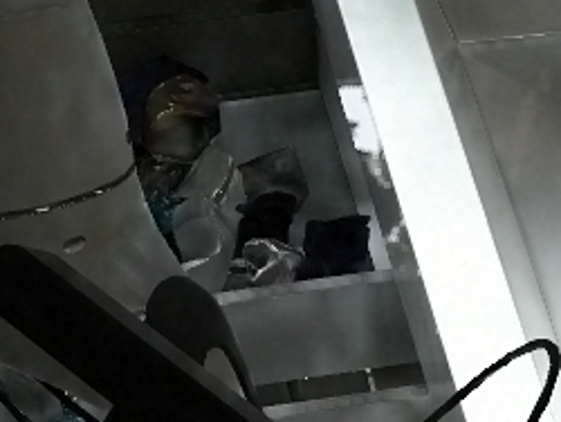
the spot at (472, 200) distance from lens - 218 centimeters.
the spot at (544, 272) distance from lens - 231 centimeters.
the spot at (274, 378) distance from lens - 244 centimeters.
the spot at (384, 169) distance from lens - 221 centimeters.
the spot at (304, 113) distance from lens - 261 centimeters.
